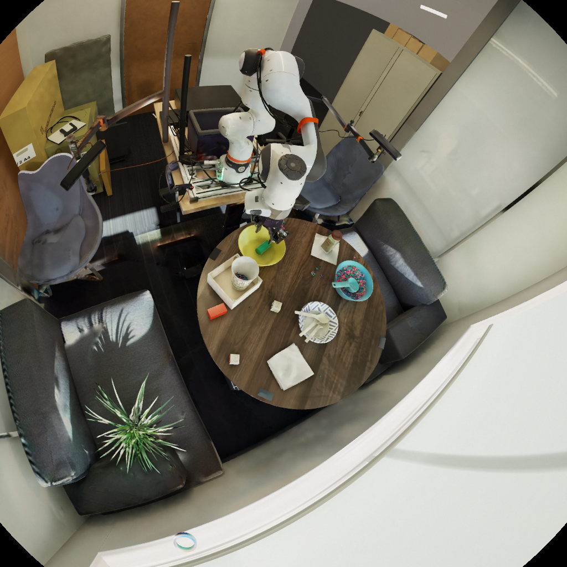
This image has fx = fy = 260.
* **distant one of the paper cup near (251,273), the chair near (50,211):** the chair
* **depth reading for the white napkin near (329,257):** 1065 mm
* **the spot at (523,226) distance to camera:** 1204 mm
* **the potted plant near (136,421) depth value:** 976 mm
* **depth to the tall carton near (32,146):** 1028 mm
